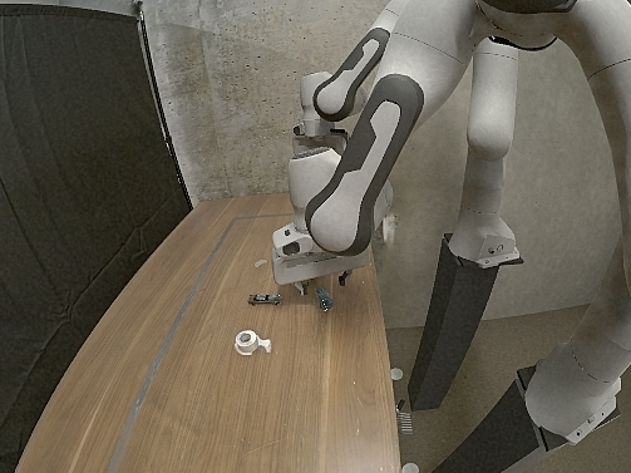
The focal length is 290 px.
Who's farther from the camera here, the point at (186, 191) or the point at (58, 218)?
The point at (186, 191)

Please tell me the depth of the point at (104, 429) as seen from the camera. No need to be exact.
13 in

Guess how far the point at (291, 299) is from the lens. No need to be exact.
25 in

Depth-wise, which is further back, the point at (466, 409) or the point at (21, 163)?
The point at (466, 409)

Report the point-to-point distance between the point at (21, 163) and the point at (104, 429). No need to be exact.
23 in

